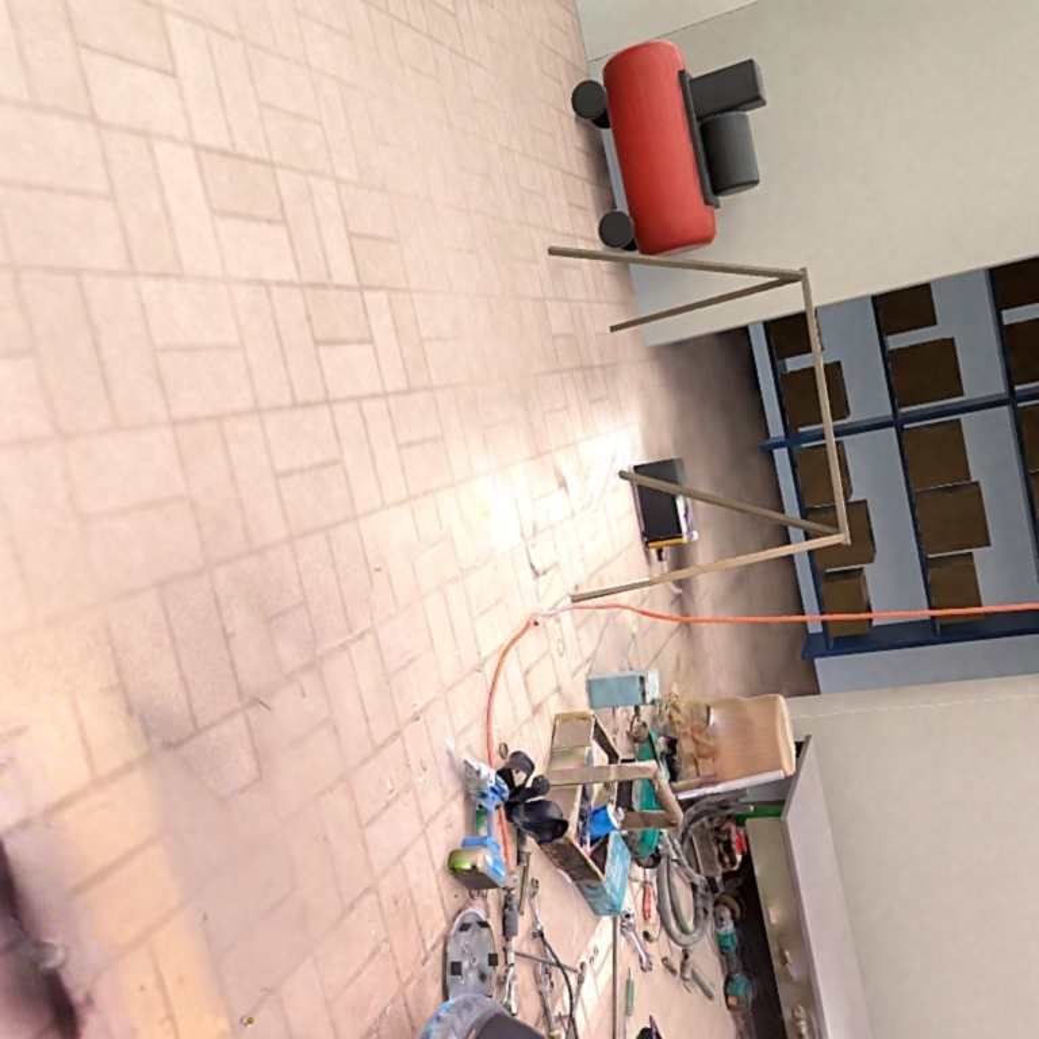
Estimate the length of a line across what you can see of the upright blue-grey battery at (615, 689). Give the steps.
True size ≈ 20.7 cm
Opposite edges: (588, 692), (658, 686)
Size in the image = √((658 - 588)² + (692 - 686)²) = 70 px
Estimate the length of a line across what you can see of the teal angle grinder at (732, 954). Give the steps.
True size ≈ 39.8 cm
Opposite edges: (727, 891), (738, 1011)
Size in the image = √((738 - 727)² + (1011 - 891)²) = 121 px
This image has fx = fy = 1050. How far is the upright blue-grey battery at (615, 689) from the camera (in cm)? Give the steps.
Depth = focal length · true size / size in the image = 1050 · 20.7 / 70 = 310.5 cm
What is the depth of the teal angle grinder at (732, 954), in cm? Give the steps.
Depth = focal length · true size / size in the image = 1050 · 39.8 / 121 = 345.4 cm
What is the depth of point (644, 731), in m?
3.147
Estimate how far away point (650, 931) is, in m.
3.079
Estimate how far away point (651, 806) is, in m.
2.992
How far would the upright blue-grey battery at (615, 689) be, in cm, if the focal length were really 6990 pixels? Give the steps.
Depth = focal length · true size / size in the image = 6990 · 20.7 / 70 = 2067.0 cm
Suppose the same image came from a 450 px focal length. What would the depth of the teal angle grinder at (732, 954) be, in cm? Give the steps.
Depth = focal length · true size / size in the image = 450 · 39.8 / 121 = 148.0 cm
